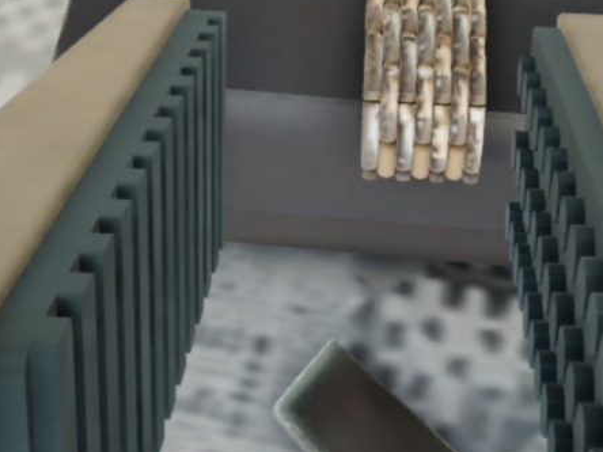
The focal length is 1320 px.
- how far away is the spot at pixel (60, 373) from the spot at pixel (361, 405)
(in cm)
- That's roughly 9.8 cm.
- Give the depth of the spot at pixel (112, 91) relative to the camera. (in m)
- It's about 0.079 m away.
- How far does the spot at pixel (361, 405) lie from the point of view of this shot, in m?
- Looks like 0.149 m.
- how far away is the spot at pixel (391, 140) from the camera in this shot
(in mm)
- I'd estimate 132 mm.
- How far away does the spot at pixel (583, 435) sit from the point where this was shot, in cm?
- It's about 6.3 cm away.
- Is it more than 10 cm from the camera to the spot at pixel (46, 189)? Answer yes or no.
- no
